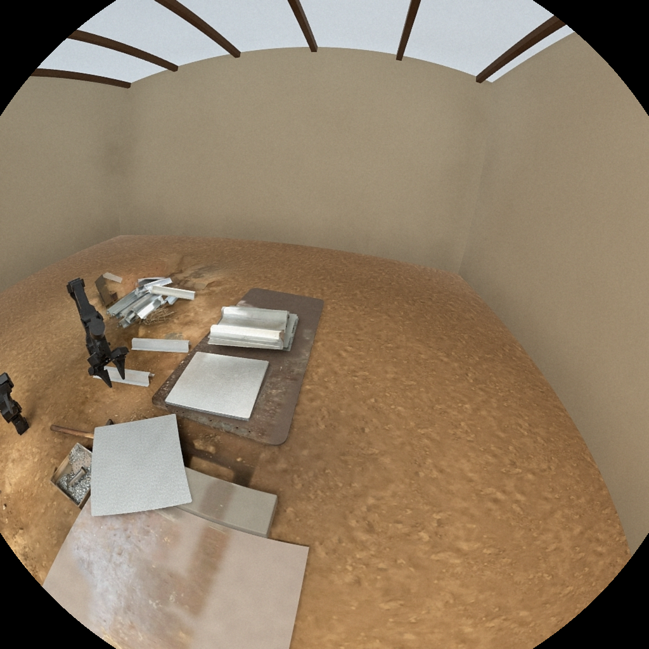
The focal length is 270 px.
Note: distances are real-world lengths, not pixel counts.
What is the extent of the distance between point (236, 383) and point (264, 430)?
23.3 cm

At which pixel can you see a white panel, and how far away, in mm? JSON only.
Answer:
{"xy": [153, 453], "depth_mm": 588}

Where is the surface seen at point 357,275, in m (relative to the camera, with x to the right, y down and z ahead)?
(0.282, -0.416, 2.214)

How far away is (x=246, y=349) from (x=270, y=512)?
2.437ft

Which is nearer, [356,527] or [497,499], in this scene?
[356,527]

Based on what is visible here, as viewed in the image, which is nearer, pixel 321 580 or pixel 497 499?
pixel 321 580

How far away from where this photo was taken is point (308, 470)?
0.69 meters

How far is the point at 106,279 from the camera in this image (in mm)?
1664

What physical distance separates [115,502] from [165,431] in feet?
0.92

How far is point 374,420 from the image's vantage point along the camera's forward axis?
2.924 feet

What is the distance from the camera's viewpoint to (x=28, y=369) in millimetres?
714

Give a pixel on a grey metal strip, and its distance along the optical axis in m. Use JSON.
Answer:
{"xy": [158, 346], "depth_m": 1.061}

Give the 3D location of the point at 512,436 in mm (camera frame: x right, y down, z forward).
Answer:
(764, 457, 824)

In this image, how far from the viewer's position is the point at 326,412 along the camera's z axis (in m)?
0.91

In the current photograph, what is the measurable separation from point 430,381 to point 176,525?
1089 millimetres

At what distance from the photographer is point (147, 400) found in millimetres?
805

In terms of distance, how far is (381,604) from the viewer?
1.171 feet

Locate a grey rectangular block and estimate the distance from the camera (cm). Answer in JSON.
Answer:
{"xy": [246, 516], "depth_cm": 50.4}

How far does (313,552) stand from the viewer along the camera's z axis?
0.48 metres

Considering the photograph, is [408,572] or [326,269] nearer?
[408,572]
